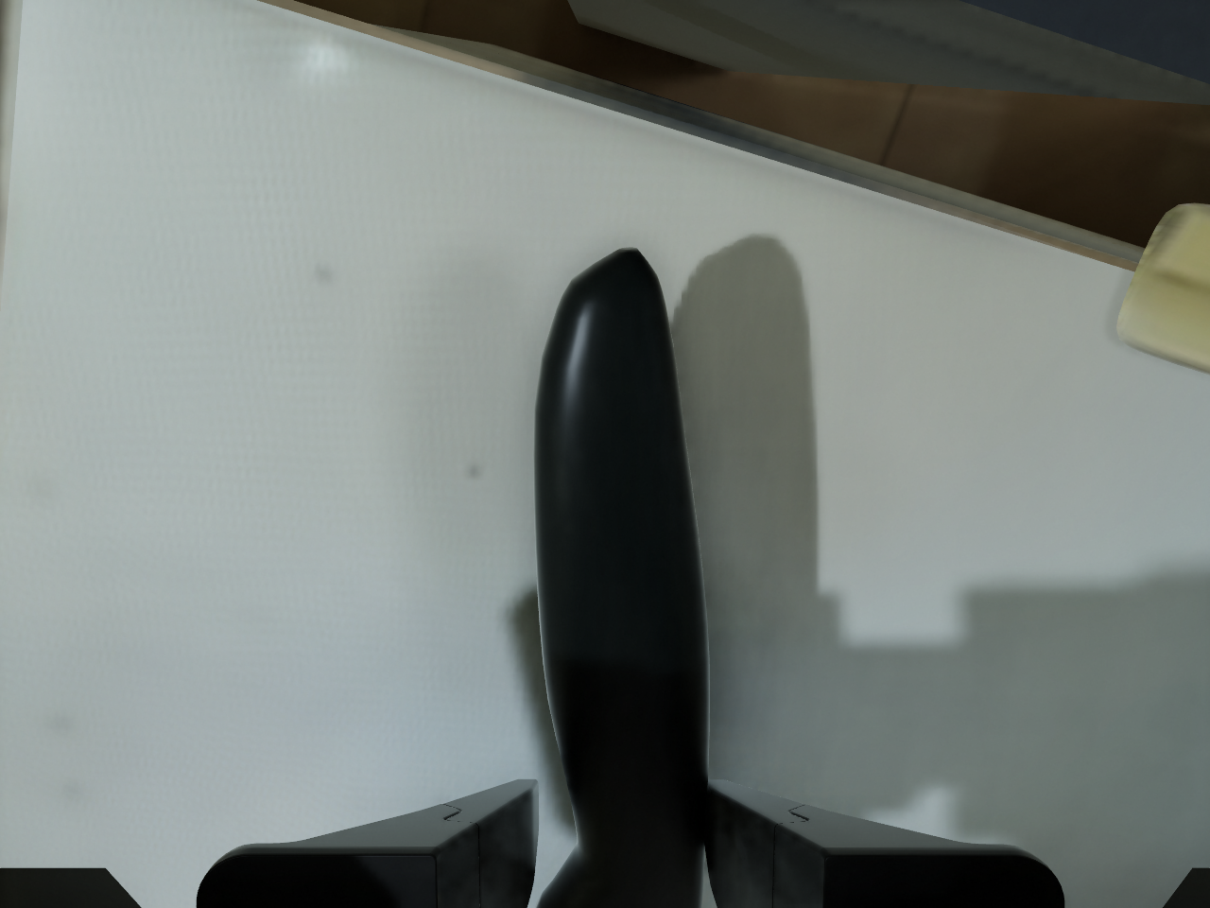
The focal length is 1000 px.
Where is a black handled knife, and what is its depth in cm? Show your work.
Pixel: (614, 687)
Endpoints: (537, 578), (703, 577)
Span in pixels = sqrt((703 - 537)^2 + (578 - 577)^2) = 166 px
Real span: about 2.7 cm
Depth = focal length * real span / span in pixels = 1000 * 2.7 / 166 = 16.3 cm
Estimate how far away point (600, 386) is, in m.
0.145
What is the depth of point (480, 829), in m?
0.140
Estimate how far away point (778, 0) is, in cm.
24.3
